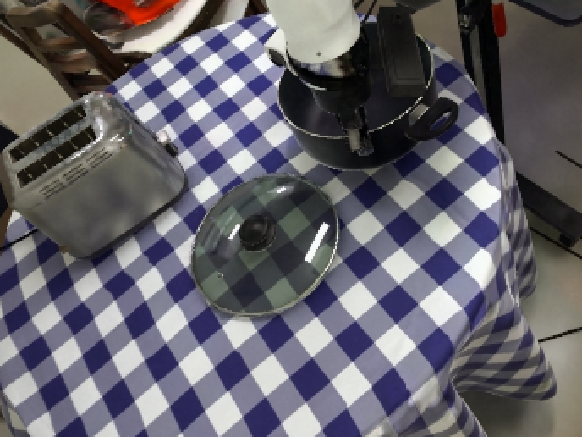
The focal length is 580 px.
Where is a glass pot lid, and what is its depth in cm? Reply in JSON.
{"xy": [293, 236], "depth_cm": 87.1}
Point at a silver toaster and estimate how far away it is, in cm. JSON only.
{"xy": [70, 161], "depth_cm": 84.6}
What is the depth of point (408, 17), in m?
0.699
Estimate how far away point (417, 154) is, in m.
0.922
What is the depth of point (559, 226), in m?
1.483
